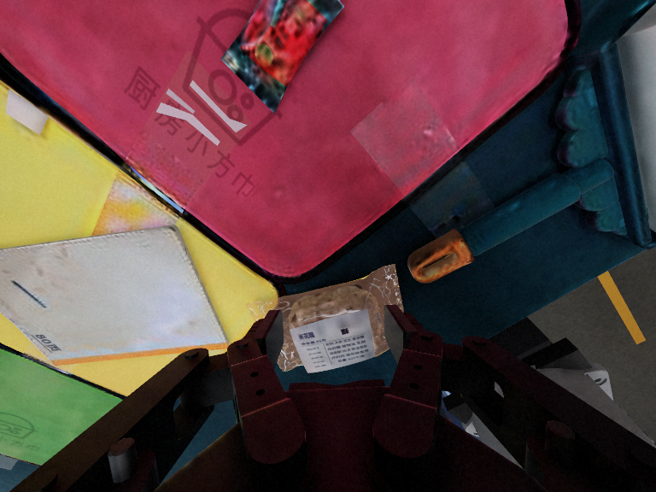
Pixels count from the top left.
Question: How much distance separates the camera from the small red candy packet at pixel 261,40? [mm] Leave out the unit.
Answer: 145

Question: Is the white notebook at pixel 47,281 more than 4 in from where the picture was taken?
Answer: Yes

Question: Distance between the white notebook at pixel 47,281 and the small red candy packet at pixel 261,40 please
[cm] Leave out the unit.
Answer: 28.8

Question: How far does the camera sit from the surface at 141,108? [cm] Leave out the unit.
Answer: 17.2

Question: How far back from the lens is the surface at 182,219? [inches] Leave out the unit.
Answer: 8.3

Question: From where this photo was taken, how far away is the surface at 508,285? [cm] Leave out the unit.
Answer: 25.2

